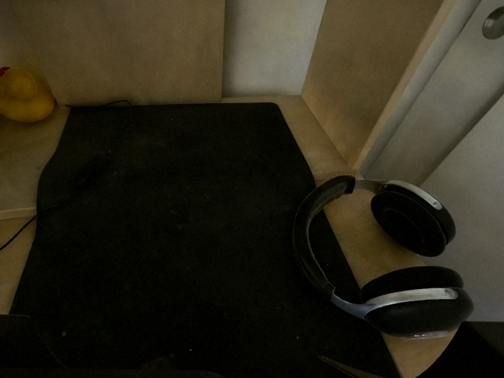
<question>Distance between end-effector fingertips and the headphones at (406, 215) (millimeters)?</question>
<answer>285 millimeters</answer>
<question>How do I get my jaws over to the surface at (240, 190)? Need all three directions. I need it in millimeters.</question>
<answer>13 millimeters left, 5 millimeters up, 287 millimeters forward</answer>
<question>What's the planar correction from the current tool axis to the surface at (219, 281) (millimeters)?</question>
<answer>37 millimeters left, 78 millimeters down</answer>
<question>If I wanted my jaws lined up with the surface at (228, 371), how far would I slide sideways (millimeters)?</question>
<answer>20 millimeters left</answer>
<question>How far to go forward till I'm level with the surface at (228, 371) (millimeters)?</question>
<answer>96 millimeters</answer>
